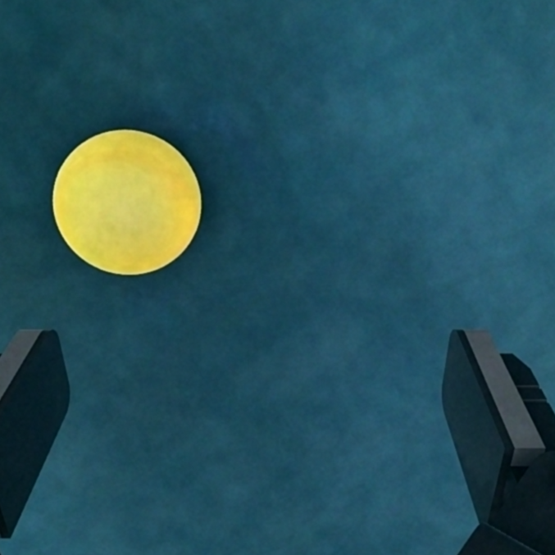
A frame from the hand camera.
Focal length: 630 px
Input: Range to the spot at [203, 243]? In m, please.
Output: 0.254
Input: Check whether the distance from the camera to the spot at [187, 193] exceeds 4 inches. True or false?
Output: true
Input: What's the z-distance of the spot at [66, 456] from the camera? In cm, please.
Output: 28.0
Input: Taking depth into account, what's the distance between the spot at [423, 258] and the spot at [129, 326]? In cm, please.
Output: 12.5
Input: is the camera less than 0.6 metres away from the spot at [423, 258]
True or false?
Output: true
